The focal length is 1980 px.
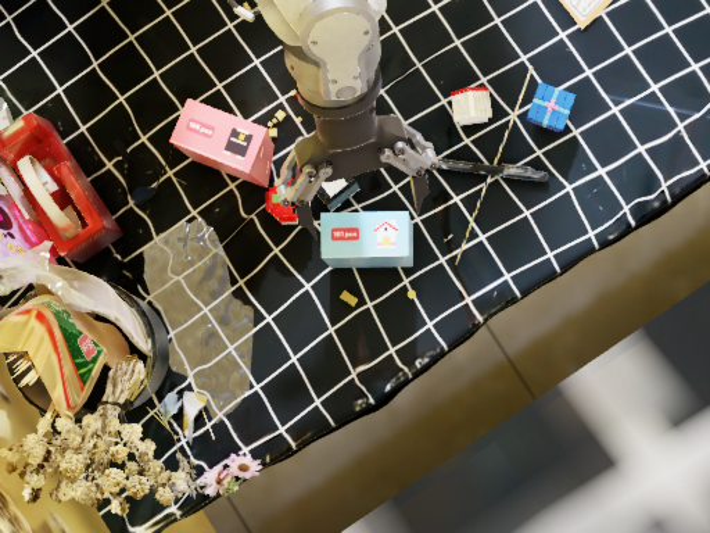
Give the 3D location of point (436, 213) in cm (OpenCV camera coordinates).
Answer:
(7.6, -5.0, 185.9)

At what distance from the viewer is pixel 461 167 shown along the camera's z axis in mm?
1849

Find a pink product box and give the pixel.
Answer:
(235, 145)

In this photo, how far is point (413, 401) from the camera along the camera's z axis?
258.3 centimetres

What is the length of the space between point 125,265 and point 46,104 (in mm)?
173

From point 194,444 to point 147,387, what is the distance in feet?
0.29

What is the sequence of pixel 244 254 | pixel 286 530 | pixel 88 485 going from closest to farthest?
pixel 88 485
pixel 244 254
pixel 286 530

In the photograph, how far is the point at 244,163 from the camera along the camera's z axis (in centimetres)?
176.6

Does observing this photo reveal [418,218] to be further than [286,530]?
No

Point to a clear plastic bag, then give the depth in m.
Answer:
(182, 263), 1.843 m

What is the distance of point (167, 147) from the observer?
1.88 metres

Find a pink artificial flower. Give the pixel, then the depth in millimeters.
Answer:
[226,482], 1814 millimeters

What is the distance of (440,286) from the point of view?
185.2 centimetres

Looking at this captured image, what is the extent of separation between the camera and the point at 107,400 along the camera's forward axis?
1.68 meters

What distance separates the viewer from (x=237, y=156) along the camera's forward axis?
176.7cm

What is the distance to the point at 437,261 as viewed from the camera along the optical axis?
185.4 centimetres

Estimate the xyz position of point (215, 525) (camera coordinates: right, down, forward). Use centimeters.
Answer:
(-18.2, 33.8, 258.7)

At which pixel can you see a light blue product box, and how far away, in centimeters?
[372,235], 175.2 centimeters

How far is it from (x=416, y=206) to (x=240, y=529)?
3.247ft

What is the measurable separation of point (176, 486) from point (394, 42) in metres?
0.52

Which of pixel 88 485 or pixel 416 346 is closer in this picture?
pixel 88 485
